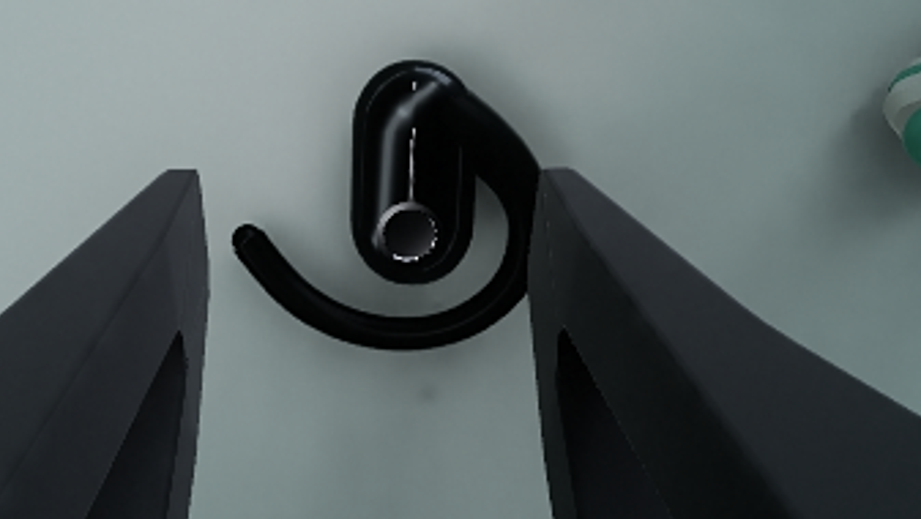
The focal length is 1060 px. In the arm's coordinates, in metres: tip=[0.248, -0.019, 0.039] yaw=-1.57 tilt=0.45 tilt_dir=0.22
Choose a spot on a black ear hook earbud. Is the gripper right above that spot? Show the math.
Black ear hook earbud: pixel (416, 233)
Spot straight below the gripper: (396, 136)
Gap right in the picture ≈ 0.003 m
Gap up in the picture ≈ -0.013 m
Picture right, in the arm's axes = (cos(yaw), sin(yaw)) = (cos(-1.57), sin(-1.57)) = (0.001, -1.000)
Picture up, in the arm's axes = (-sin(yaw), cos(yaw)) = (1.000, 0.001)
Move = gap right × picture right + gap up × picture up = 0.003 × (0.001, -1.000) + (-0.013) × (1.000, 0.001) = (-0.013, -0.003) m
New position = tip + move = (0.248, -0.019) + (-0.013, -0.003) = (0.235, -0.022) m
Distance to move = √((-0.013)² + (-0.003)²) = 0.013 m
Lined up (within 0.02 m)? 0.013 < 0.02, so yes
